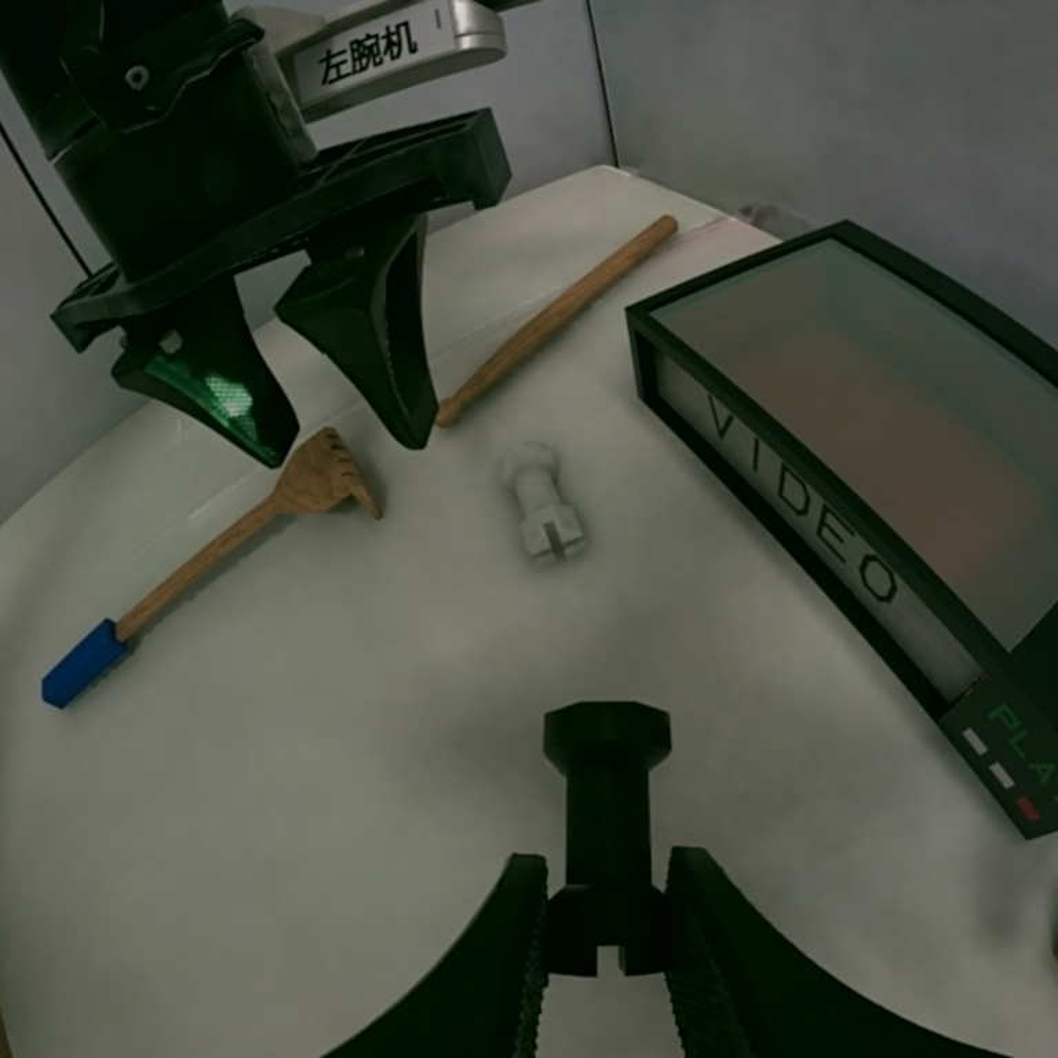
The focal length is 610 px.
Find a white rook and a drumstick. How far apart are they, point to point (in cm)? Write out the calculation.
White rook: at (547, 532), depth ≈ 21.6 cm
Drumstick: at (591, 289), depth ≈ 31.0 cm
Offset across the image ≈ 13.1 cm
Depth offset = 31.0 − 21.6 = 9.4 cm
Total distance = √(offset across the image² + depth offset²) = √(13.1² + 9.4²) = 16.1 cm
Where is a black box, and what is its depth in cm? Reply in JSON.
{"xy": [969, 504], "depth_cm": 15.5}
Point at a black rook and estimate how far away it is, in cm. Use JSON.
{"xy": [582, 740], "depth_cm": 9.3}
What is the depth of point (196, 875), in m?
0.171
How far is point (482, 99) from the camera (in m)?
0.358
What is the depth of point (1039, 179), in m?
0.180
